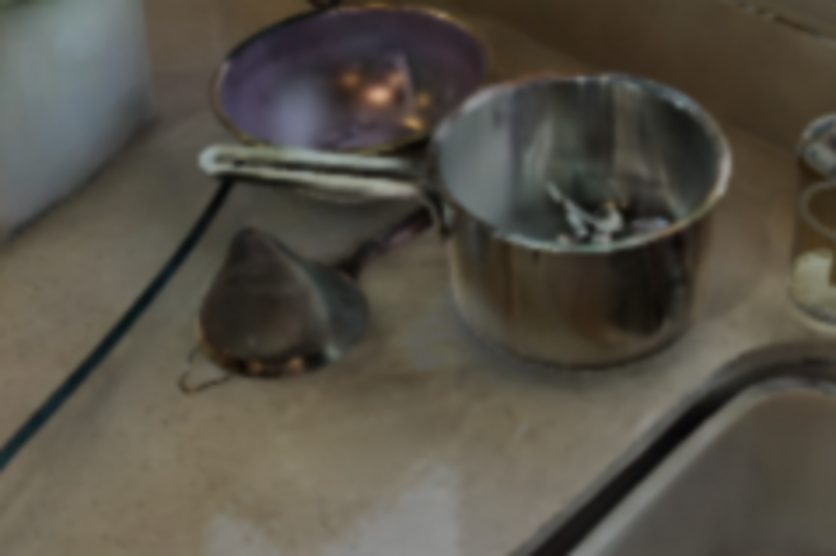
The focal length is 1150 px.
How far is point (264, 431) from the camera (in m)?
0.638
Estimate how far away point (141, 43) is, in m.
0.851
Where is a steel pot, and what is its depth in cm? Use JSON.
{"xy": [655, 166], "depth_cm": 72.9}
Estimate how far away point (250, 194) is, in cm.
81.1
